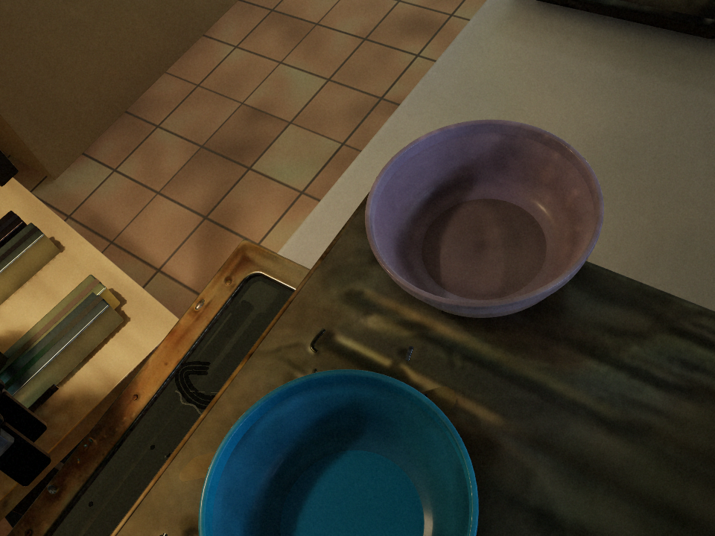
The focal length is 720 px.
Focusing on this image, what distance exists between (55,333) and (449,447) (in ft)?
2.352

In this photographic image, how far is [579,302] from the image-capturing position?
0.367m

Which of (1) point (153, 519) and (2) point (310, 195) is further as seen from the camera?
(2) point (310, 195)

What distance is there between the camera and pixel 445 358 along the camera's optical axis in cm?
36.4

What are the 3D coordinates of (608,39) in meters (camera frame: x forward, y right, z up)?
(0.821, 0.285, 0.260)

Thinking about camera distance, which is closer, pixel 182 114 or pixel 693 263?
pixel 693 263

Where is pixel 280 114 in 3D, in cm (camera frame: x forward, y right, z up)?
(221.9, -24.0, 47.8)

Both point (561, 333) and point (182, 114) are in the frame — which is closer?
point (561, 333)

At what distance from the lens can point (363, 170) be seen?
78.4cm

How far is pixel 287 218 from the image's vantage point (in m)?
1.986

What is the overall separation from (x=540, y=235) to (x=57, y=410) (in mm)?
705

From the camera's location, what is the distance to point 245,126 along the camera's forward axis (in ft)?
7.278

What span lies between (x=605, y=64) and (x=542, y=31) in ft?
0.299

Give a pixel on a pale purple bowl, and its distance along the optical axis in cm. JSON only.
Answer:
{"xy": [488, 231], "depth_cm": 39.7}

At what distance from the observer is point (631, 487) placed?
315 mm

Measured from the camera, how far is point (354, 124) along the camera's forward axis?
7.001 ft

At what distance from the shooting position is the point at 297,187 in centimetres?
204.1

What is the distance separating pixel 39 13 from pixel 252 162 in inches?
28.13
